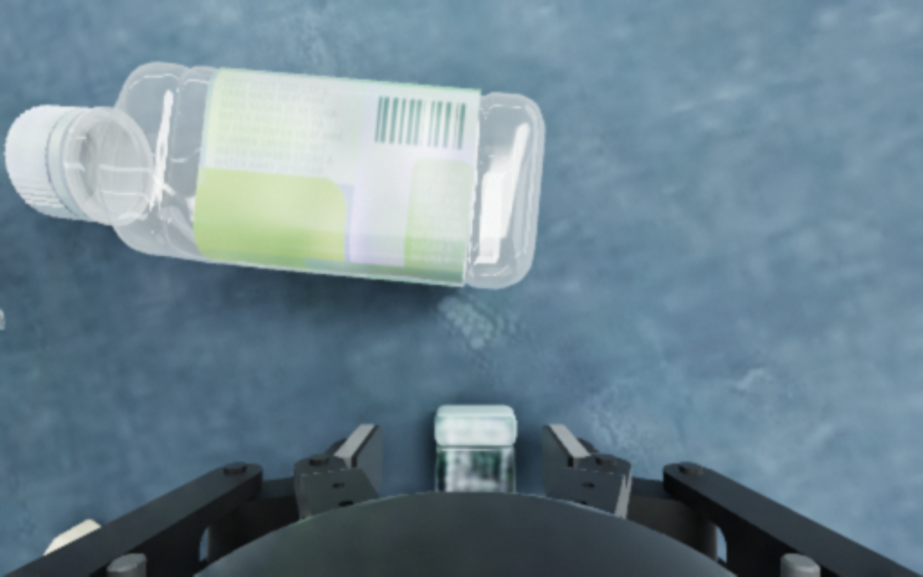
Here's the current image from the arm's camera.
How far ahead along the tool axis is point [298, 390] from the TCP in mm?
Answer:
19
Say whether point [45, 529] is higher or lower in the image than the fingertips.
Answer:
lower
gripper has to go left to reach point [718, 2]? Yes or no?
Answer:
no
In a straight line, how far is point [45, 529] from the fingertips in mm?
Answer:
161
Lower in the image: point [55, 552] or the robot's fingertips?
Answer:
point [55, 552]
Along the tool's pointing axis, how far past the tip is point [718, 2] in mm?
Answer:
16
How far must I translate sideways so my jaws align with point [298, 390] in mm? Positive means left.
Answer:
+62
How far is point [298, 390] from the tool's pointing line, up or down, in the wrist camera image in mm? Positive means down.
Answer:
-19
